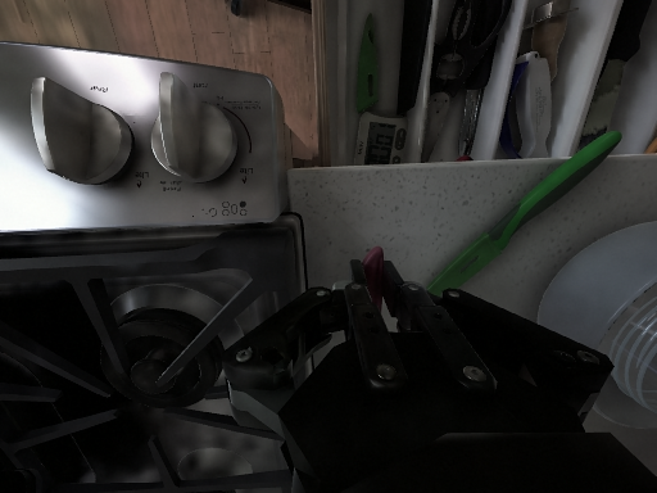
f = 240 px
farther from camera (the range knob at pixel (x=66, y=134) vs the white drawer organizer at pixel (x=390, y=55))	white drawer organizer
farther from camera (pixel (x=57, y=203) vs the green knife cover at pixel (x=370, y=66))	green knife cover at pixel (x=370, y=66)
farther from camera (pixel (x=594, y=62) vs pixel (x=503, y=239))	pixel (x=594, y=62)
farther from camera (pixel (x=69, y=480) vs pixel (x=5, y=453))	pixel (x=69, y=480)
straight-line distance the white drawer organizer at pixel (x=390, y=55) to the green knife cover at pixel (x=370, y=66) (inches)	1.1
